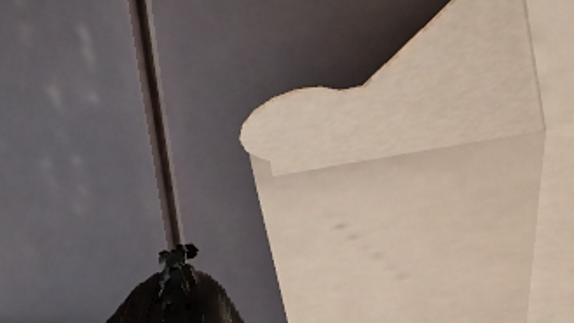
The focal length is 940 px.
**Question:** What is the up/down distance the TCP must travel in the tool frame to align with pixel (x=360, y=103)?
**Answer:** up: 0.3 centimetres

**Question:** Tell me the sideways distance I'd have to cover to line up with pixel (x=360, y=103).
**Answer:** right: 2.6 centimetres

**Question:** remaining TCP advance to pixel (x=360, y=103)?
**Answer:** 4.6 centimetres

